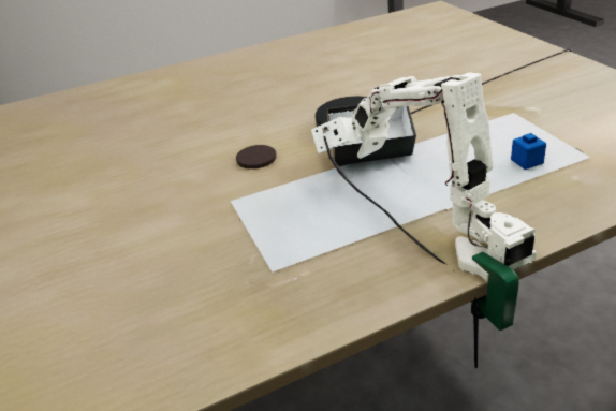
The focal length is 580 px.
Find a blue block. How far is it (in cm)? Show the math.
Location: (525, 151)
Opposite edges: (528, 133), (528, 168)
Size in the image = 168 - 133 = 35 px
Actual size ≈ 6.1 cm
Depth = focal length · actual size / size in the image = 580 · 6.1 / 35 = 101.1 cm
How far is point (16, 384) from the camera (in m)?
0.701
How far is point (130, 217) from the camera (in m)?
0.973
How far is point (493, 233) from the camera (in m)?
0.767
